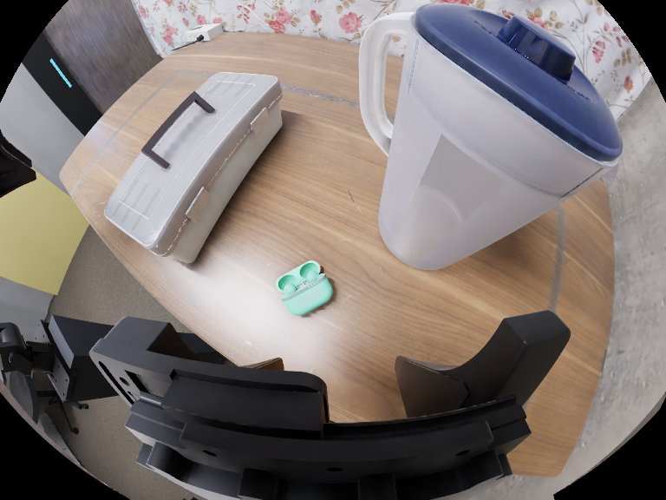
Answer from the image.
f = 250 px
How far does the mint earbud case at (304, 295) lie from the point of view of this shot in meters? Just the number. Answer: 0.284
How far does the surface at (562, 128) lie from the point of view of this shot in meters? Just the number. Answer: 0.064
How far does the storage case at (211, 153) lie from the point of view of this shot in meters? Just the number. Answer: 0.265
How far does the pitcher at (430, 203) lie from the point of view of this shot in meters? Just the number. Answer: 0.176
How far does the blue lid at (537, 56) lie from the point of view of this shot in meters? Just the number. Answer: 0.073
